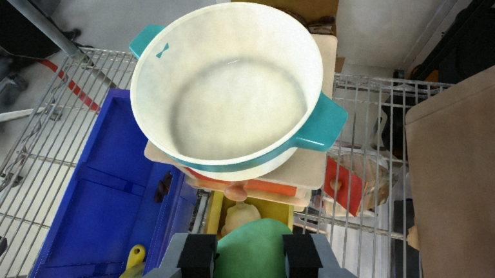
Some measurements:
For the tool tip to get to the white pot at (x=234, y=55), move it 1.2 centimeters to the left, 7.0 centimeters up and 16.8 centimeters forward.
